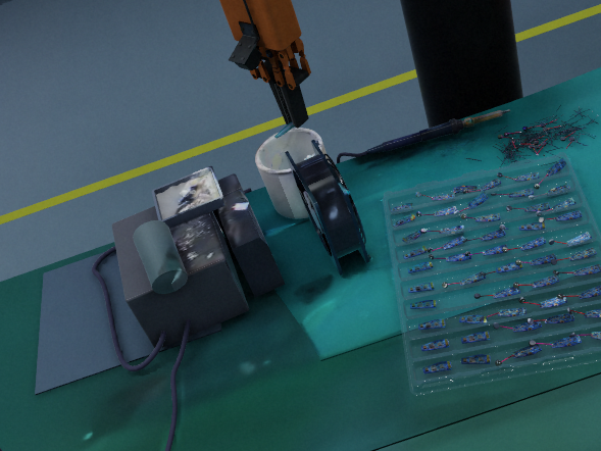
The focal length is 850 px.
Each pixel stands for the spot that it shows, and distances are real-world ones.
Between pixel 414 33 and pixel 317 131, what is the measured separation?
4.216ft

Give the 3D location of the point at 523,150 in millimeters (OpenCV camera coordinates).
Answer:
(281, -94, 1058)

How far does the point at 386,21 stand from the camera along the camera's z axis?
9.367ft

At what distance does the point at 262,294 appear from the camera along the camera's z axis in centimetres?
100.6

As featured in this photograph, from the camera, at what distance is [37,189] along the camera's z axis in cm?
270.3

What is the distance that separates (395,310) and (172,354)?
0.26m

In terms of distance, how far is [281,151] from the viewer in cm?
110.1

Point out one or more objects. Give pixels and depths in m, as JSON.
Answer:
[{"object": "dark fume extractor fan", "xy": [327, 219], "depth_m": 0.934}, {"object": "soldering station", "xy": [183, 281], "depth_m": 0.912}, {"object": "grey mat", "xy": [62, 337], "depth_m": 1.045}, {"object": "dark soldering iron", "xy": [434, 131], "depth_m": 1.109}]

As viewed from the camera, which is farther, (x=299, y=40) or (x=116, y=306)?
(x=116, y=306)

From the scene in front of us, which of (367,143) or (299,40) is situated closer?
(299,40)

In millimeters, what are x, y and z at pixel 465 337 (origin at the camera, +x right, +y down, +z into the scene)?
(170, 115, 871)

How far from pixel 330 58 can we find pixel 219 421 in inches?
80.68

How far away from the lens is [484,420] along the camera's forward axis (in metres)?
0.80

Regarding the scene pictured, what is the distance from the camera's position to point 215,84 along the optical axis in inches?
112.94

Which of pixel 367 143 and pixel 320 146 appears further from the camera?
pixel 367 143

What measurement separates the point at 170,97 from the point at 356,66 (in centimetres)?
65.5

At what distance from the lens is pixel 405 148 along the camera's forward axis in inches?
44.33

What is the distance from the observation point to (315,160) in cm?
96.7
